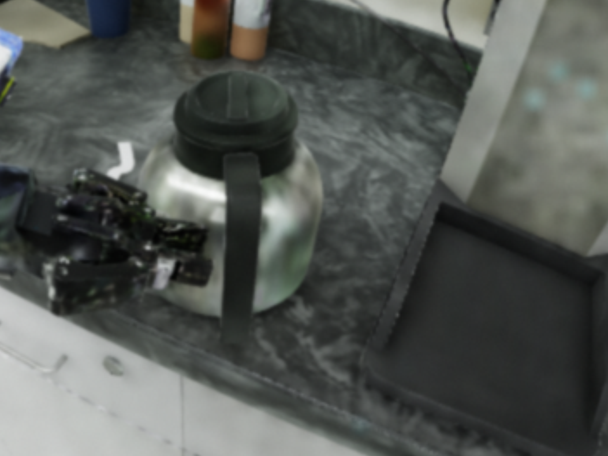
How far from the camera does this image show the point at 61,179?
58.7 cm

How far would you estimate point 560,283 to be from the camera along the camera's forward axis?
0.56 meters

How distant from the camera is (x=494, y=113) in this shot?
1.712 ft

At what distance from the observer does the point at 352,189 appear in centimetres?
64.8

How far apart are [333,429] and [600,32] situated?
1.335 ft

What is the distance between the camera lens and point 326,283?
1.734 ft

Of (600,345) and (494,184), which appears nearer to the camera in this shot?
(600,345)

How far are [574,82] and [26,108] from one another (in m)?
0.65

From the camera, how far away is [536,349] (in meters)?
0.48

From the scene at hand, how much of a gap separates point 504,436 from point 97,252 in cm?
33.7

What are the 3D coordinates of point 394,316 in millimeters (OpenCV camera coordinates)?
(75, 72, 463)

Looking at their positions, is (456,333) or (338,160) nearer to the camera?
(456,333)

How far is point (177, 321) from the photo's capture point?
0.47 meters

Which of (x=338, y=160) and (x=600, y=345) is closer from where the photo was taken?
(x=600, y=345)

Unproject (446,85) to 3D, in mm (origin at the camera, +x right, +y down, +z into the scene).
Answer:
(220, -224, 850)

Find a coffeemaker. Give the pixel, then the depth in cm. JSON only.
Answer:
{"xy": [510, 262], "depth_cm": 56.9}

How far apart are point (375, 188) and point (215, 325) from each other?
277mm

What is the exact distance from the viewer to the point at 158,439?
1.957 ft
